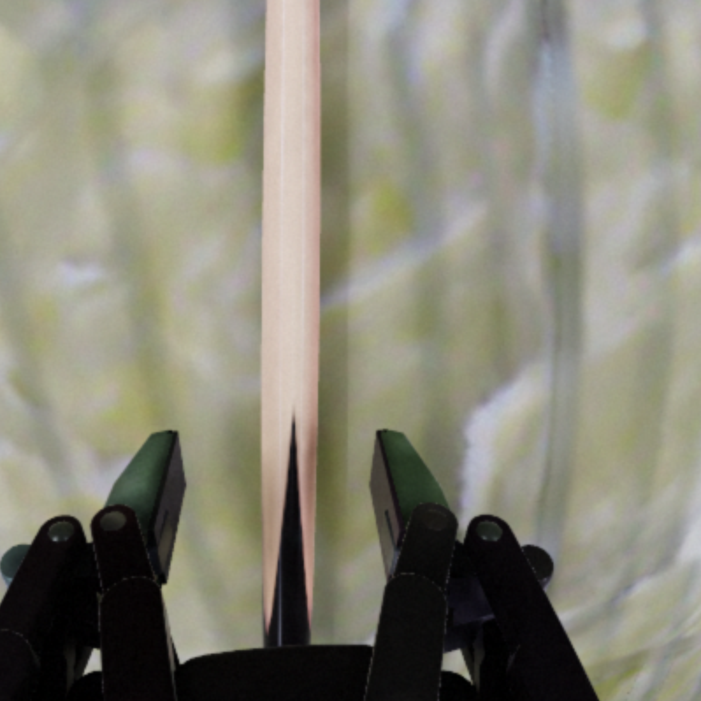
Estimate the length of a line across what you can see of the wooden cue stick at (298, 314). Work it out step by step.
Physical size: about 1.4 cm
Endpoints: (262, 314), (319, 314)
Apparent size = 319 - 262 = 57 px
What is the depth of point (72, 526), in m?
0.113
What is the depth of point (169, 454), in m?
0.140
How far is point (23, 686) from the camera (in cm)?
8.3
